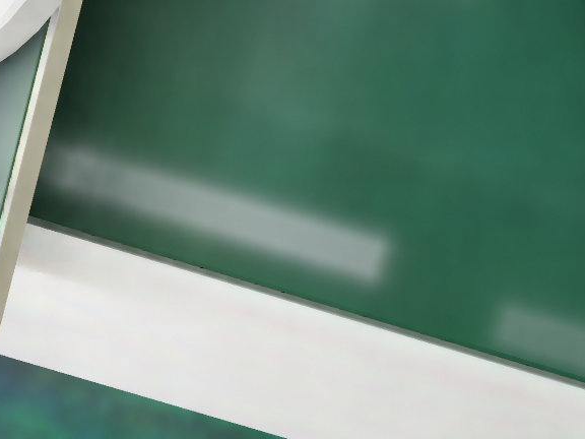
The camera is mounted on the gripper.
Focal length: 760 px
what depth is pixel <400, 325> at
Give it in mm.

Roughly 221 mm.

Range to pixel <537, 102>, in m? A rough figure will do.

Depth: 0.21 m.

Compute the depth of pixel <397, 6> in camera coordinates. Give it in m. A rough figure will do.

0.21 m from the camera.

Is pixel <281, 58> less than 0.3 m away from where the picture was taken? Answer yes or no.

yes

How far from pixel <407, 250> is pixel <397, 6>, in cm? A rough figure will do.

Straight line: 7 cm.

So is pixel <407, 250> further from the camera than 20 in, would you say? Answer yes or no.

no

